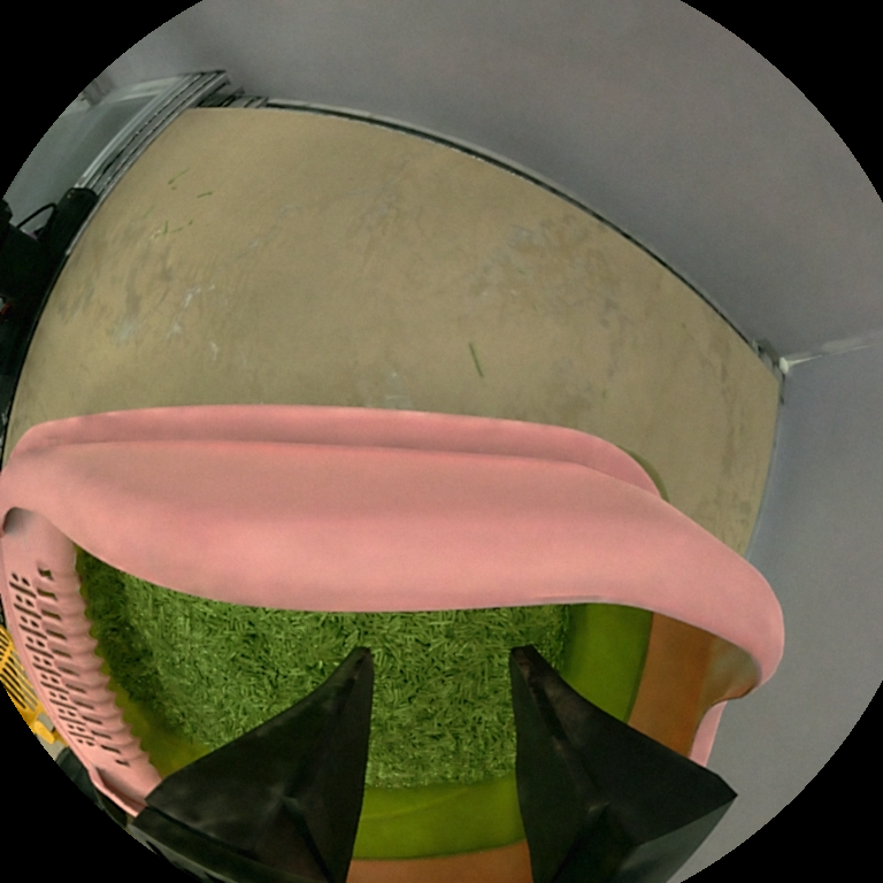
Prompt: I need to know whether point 434,676 is less than 7 centimetres from the hand's fingertips. Reply YES or NO.
Response: NO

Prompt: how far to strafe and how far to raise or lower to aim at point 627,431
In cm, please. Use a full sentence.
Response: The gripper is lined up with point 627,431 once it moves 12 centimetres to the right and 10 centimetres up.

Prompt: In a straight line, how far is point 159,179 from the fingertips? In cm, please. Use a full sentence.
Response: Distance from the claw tips to point 159,179 is estimated at 40 centimetres.

